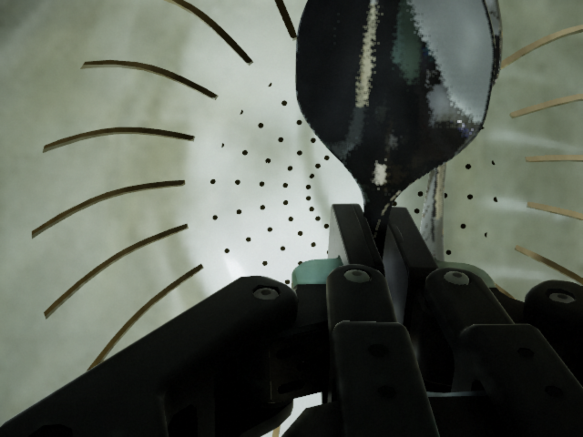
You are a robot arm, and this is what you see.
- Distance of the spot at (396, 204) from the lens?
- 28.9cm
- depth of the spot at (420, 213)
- 28.7cm
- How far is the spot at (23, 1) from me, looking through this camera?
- 13.0cm
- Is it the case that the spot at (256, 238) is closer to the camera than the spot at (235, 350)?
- no
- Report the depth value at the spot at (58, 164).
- 21.3cm
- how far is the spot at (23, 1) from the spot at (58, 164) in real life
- 8.9cm
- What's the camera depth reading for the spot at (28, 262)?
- 20.9cm
